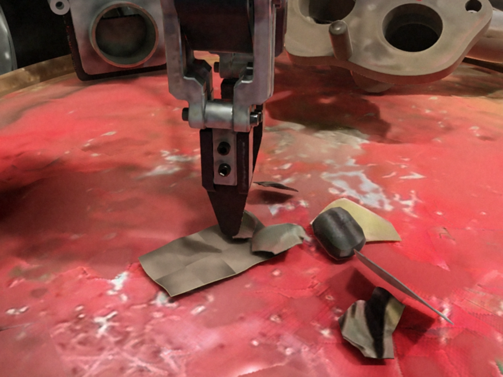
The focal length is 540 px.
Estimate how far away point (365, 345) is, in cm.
21.6
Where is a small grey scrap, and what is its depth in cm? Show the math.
Pixel: (275, 236)
Edges: (251, 242), (304, 235)
Apparent size = √((304 − 251)² + (242 − 235)²) = 53 px
Physical size ≈ 2.6 cm
Depth = focal length × physical size ÷ apparent size = 540 × 2.6 ÷ 53 = 26.5 cm
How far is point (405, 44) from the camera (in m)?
0.40
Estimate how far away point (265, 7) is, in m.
0.17
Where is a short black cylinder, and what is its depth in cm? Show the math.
Pixel: (338, 245)
Edges: (322, 246), (355, 220)
Apparent size = √((355 − 322)² + (246 − 220)²) = 42 px
Physical size ≈ 2.1 cm
Depth = focal length × physical size ÷ apparent size = 540 × 2.1 ÷ 42 = 27.0 cm
